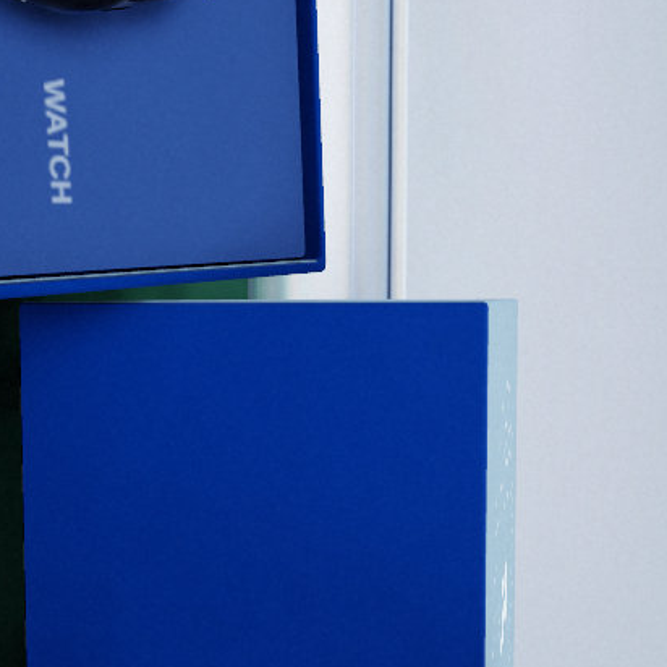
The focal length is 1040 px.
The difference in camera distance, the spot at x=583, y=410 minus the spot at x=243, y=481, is 0.324 m.
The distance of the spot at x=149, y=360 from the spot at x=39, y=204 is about 0.031 m.
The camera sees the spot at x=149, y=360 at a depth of 0.165 m.
